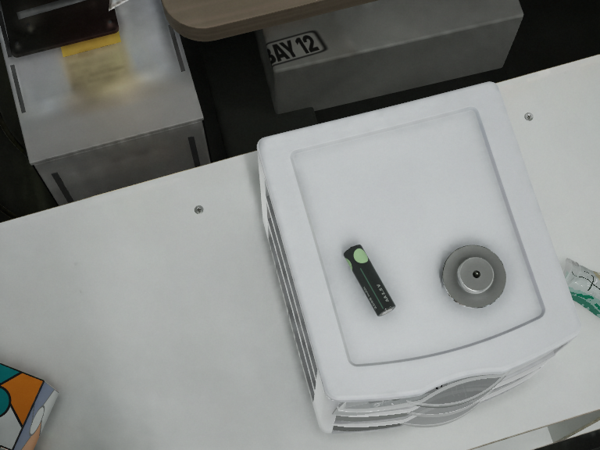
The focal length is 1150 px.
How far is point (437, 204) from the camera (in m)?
0.805
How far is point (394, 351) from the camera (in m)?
0.774
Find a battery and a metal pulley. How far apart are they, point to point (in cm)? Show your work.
Battery: at (367, 269), depth ≈ 77.4 cm
Metal pulley: at (474, 270), depth ≈ 77.2 cm
Offset in the image plane ≈ 7.2 cm
Depth offset = 77.4 − 77.2 = 0.2 cm
Straight-line distance = √(offset in the image plane² + depth offset²) = √(7.2² + 0.2²) = 7.2 cm
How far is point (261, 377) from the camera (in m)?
0.941
